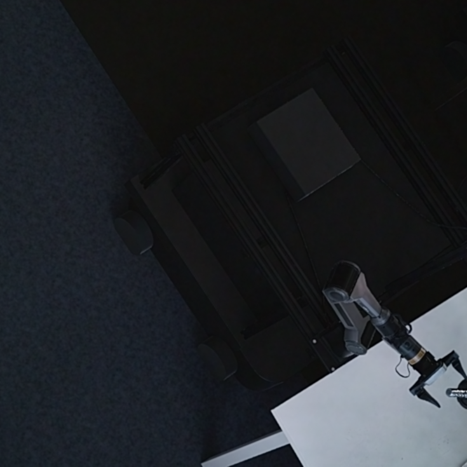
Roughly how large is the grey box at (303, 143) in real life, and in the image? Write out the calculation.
True size ≈ 26.2 cm
Opposite edges: (278, 106), (328, 181)
Apparent size = √((328 − 278)² + (181 − 106)²) = 90 px
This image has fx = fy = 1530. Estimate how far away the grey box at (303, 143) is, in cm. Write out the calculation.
Depth = focal length × true size ÷ apparent size = 1530 × 26.2 ÷ 90 = 445.4 cm
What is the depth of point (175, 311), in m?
5.01
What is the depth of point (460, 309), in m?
4.54
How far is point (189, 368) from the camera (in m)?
4.97
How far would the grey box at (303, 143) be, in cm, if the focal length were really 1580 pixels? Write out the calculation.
Depth = focal length × true size ÷ apparent size = 1580 × 26.2 ÷ 90 = 460.0 cm
